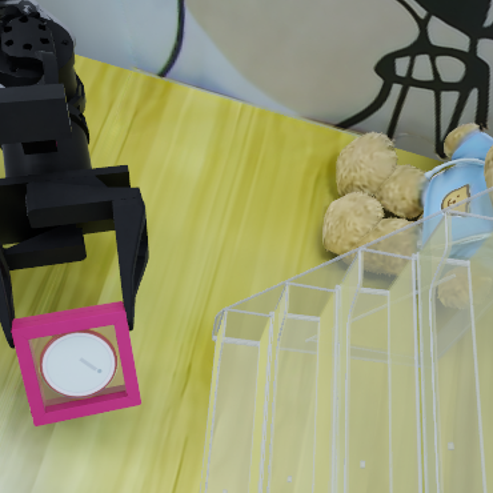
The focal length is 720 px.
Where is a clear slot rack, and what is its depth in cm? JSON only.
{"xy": [332, 377], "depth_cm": 56.6}
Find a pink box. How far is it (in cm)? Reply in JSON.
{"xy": [65, 384], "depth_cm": 46.3}
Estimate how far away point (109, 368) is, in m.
0.469
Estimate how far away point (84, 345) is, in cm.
45.8
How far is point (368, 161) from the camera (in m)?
0.757
